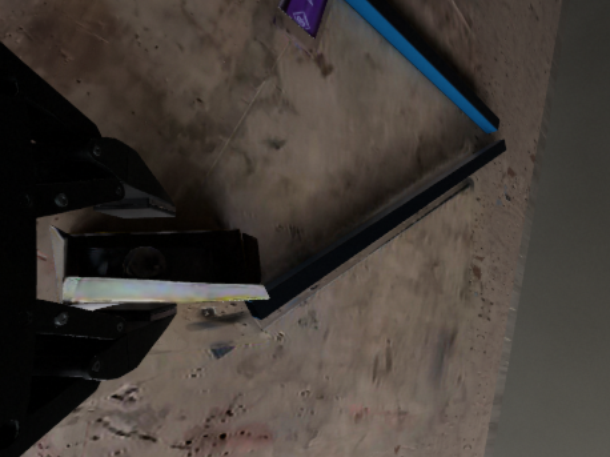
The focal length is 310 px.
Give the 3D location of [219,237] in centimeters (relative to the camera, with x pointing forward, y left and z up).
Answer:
(36.4, 9.3, -1.7)

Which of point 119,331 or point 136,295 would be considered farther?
point 136,295

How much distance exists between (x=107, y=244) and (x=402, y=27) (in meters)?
0.521

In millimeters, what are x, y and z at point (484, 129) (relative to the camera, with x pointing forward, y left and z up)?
(687, -403, 205)

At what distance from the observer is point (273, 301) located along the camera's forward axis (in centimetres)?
36.7

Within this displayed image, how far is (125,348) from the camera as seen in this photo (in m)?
0.113

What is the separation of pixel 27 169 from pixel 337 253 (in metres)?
0.371

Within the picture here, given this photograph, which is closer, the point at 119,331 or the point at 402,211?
the point at 119,331

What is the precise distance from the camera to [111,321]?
0.354ft

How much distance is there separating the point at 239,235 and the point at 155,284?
0.345ft

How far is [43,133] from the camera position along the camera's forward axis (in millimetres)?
109

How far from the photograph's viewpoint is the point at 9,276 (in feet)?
0.216

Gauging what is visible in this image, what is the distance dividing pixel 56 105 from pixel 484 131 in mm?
777

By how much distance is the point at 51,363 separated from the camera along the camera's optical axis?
0.319 feet

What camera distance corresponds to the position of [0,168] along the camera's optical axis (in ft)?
0.219

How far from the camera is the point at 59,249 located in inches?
8.90

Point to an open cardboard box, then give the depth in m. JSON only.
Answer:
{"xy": [143, 276], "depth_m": 0.274}

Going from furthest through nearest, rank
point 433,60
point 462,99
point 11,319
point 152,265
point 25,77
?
point 462,99, point 433,60, point 152,265, point 25,77, point 11,319
